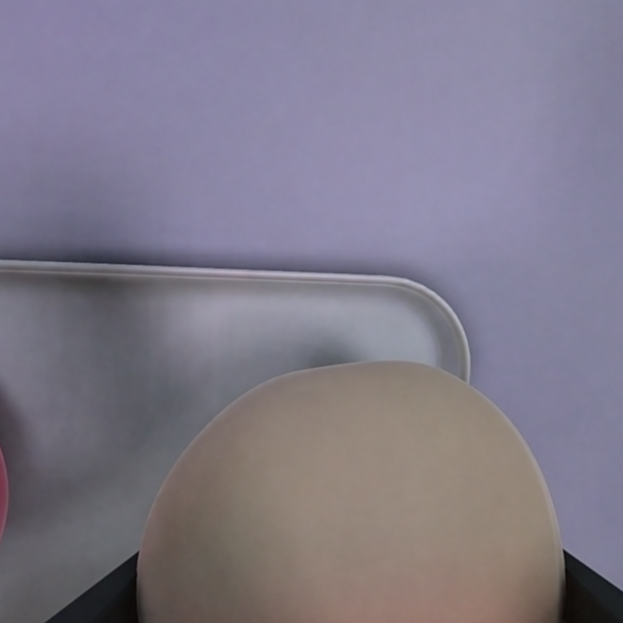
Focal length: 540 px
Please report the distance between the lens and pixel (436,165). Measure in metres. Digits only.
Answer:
0.168
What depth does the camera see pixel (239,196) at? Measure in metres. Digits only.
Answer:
0.158
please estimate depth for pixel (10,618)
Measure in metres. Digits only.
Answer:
0.153
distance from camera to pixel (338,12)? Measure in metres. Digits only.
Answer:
0.159
